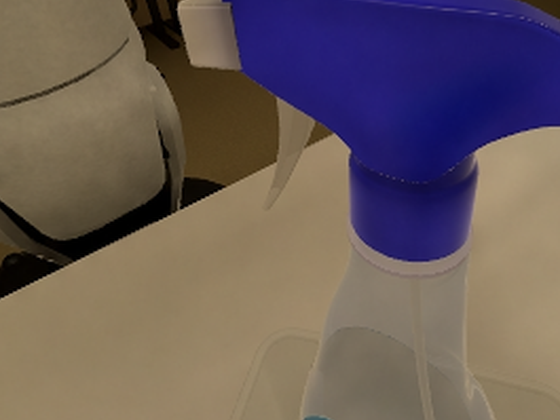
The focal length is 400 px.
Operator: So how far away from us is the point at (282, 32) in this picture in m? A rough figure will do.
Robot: Around 0.07 m.
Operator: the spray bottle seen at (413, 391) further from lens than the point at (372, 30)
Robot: yes
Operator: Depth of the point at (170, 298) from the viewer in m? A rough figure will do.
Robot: Around 0.38 m.
